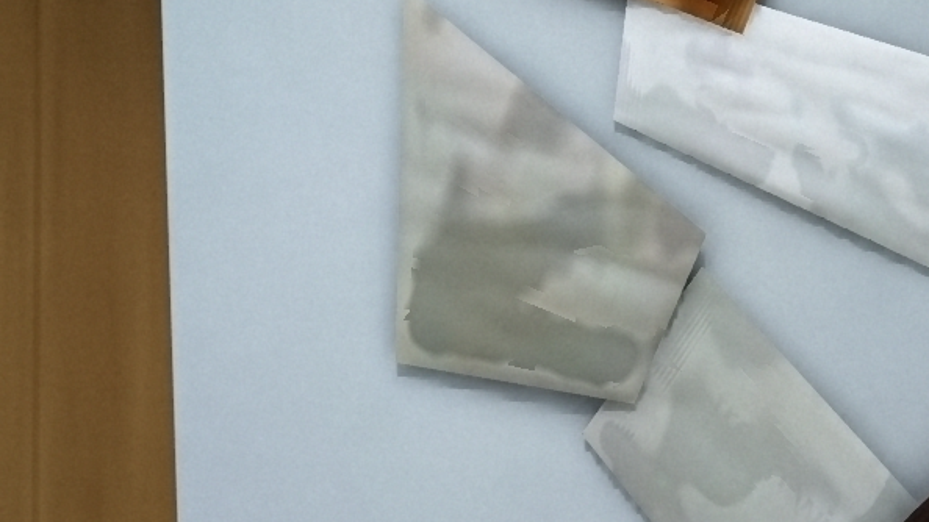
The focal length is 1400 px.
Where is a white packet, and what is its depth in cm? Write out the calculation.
Location: (804, 94)
Edges: (775, 196), (827, 26)
Size in pixels = sqrt((827 - 775)^2 + (196 - 26)^2) = 178 px
Physical size ≈ 6.1 cm
Depth = focal length * physical size / size in pixels = 1400 * 6.1 / 178 = 48.0 cm
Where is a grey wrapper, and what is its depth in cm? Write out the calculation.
Location: (504, 293)
Edges: (398, 191), (663, 197)
Size in pixels = sqrt((663 - 398)^2 + (197 - 191)^2) = 265 px
Physical size ≈ 8.6 cm
Depth = focal length * physical size / size in pixels = 1400 * 8.6 / 265 = 45.4 cm
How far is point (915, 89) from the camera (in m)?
0.474
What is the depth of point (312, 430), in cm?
44.7
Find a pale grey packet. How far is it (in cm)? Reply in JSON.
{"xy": [696, 461], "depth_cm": 44.8}
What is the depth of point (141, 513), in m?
1.149
